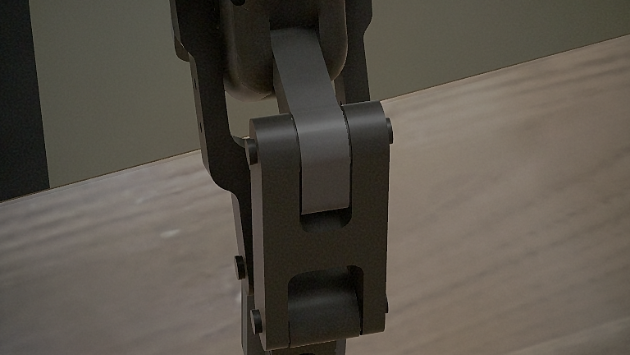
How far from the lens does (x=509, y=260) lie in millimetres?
728

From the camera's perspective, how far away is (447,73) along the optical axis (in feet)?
6.218

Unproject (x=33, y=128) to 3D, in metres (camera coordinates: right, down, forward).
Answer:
(-0.130, -0.023, 1.110)

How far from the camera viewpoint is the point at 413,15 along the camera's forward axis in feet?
6.335

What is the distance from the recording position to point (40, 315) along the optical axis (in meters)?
0.713

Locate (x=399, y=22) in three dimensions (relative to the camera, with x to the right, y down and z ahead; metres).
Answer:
(0.068, -0.124, 1.926)

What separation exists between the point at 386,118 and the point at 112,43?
4.839 ft

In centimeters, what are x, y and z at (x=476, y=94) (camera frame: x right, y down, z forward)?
(5.1, -2.6, 76.7)

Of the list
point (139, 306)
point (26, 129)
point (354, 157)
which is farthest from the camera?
point (26, 129)

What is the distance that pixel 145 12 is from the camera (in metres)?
1.927

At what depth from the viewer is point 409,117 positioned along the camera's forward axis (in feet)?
2.496

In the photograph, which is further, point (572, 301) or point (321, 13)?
point (572, 301)

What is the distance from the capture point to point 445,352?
708 mm

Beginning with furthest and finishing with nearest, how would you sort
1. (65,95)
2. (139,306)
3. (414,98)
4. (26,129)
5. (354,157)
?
(65,95) > (26,129) > (414,98) > (139,306) > (354,157)

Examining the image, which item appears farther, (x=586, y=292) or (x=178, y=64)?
(x=178, y=64)

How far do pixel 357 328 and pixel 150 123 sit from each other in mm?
1393

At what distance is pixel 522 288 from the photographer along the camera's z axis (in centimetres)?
72.2

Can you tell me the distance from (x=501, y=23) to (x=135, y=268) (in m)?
1.230

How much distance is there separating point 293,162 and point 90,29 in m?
1.491

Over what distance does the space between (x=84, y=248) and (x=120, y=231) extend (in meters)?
0.013

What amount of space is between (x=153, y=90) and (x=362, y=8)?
1407 mm

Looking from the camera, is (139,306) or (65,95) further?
(65,95)

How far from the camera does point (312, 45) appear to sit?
456 millimetres
